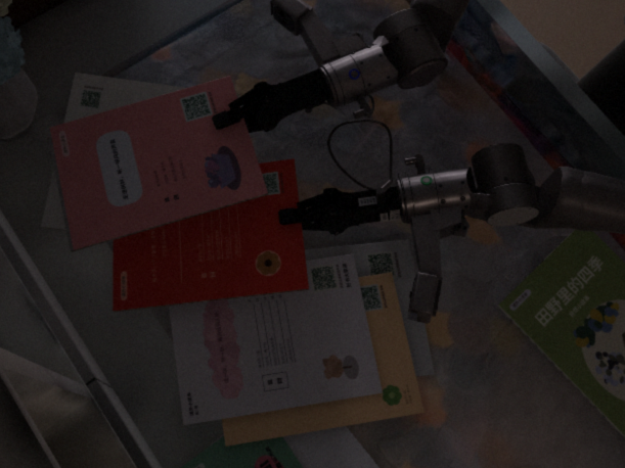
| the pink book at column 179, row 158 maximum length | 23.9 centimeters. |
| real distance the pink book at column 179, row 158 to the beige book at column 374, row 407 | 37.7 centimeters. |
